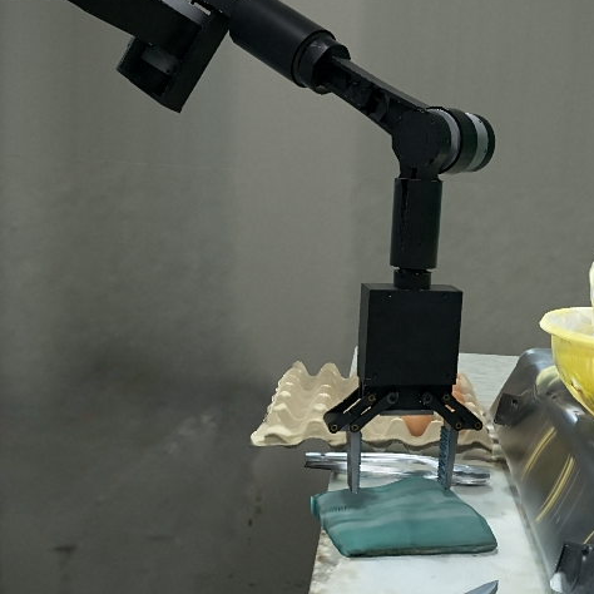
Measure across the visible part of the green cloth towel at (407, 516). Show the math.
Real size ~ 16.0 cm
Edges: (318, 520), (479, 514)
Size in pixels = sqrt((479 - 318)**2 + (520 - 514)**2) = 161 px
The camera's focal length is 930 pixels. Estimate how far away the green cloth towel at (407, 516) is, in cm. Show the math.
Distance = focal length * real size / size in pixels = 930 * 16.0 / 161 = 92.4 cm
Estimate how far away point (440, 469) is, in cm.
94.1
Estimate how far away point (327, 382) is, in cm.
130.9
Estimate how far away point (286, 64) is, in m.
0.969
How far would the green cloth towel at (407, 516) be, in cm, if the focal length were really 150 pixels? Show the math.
Distance = focal length * real size / size in pixels = 150 * 16.0 / 161 = 14.9 cm
